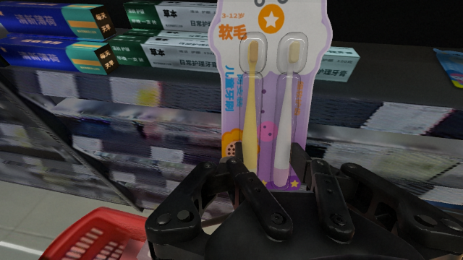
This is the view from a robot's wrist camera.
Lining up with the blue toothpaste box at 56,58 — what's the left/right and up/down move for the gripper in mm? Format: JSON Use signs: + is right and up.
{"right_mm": -373, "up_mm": 99}
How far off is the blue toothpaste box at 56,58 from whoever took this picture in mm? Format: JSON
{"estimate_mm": 320}
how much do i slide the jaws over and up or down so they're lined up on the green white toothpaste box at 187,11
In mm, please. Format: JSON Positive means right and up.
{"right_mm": -131, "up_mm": 190}
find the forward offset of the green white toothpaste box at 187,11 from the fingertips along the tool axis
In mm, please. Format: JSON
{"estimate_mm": 243}
